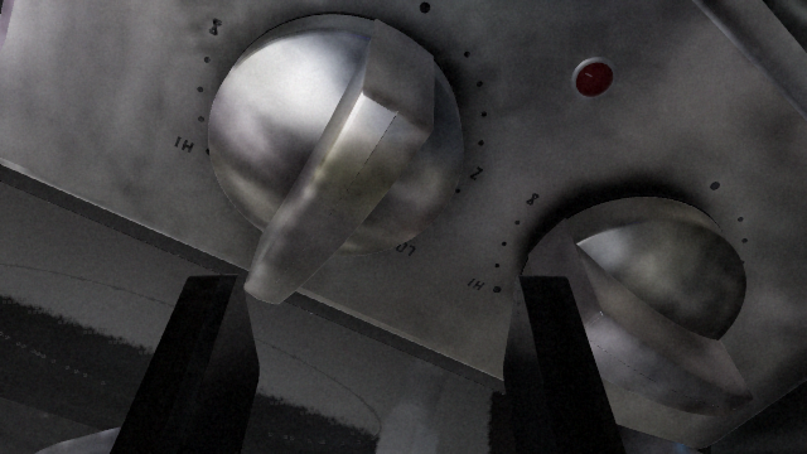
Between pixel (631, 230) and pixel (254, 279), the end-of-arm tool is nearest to pixel (254, 279).
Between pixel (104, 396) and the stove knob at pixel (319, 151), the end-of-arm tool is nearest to the stove knob at pixel (319, 151).
